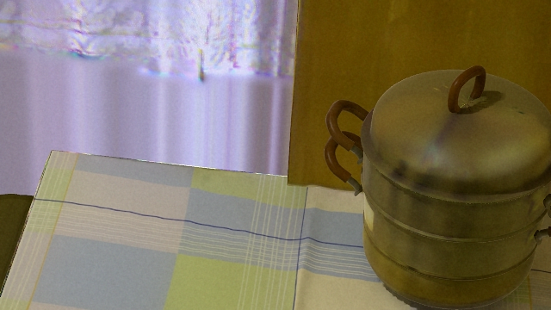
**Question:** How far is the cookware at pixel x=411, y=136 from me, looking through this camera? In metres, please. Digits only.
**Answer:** 2.34

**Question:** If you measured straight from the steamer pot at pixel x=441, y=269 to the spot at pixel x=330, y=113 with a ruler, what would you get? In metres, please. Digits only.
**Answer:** 0.27

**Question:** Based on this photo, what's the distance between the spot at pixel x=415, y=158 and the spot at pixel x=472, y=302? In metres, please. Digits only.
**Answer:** 0.25

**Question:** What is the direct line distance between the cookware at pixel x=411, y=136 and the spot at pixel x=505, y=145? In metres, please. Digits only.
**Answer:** 0.12

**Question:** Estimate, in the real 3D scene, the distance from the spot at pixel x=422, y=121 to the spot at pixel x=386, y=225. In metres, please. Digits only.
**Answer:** 0.16

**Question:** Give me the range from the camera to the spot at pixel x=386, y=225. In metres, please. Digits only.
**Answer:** 2.40

